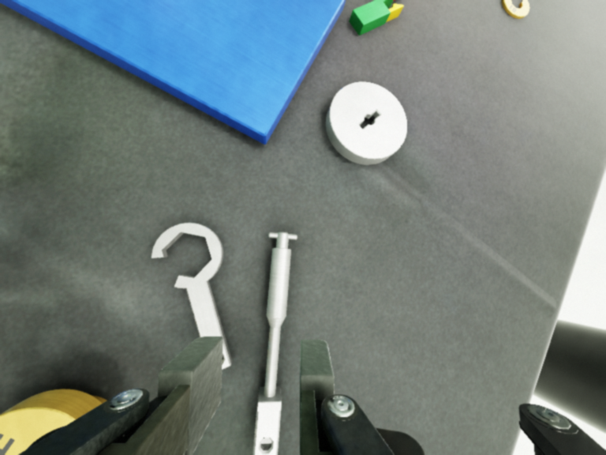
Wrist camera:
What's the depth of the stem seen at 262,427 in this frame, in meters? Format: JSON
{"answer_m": 0.101}
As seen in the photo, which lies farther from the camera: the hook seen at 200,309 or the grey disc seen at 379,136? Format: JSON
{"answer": "grey disc"}
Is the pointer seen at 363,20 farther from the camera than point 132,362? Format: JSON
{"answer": true}
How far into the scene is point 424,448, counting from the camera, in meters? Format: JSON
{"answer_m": 0.126}
